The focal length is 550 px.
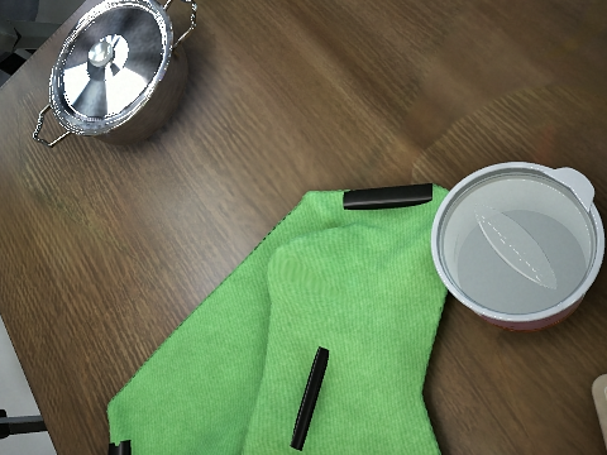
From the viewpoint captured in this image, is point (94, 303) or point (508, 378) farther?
point (94, 303)

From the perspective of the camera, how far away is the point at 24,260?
399mm

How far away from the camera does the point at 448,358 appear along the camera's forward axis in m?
0.27

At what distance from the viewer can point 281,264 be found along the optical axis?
281 mm

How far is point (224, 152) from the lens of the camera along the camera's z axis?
1.159 ft

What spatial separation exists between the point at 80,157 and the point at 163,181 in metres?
0.08

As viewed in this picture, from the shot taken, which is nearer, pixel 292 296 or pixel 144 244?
pixel 292 296

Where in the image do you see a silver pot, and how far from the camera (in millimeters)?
(148,125), 368 millimeters

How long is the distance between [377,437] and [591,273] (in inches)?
4.96

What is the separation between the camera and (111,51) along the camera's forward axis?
1.185 ft

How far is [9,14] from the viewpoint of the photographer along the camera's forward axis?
859 mm

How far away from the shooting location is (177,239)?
1.149 ft

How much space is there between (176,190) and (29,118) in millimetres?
163

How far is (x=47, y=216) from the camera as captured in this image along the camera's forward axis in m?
0.40

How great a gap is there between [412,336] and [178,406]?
14.3 centimetres

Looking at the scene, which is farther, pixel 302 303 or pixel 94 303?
pixel 94 303

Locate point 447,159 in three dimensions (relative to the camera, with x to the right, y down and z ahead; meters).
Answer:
(0.077, -0.036, 0.292)

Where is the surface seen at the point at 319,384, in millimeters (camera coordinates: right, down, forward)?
(8, 78, 271)
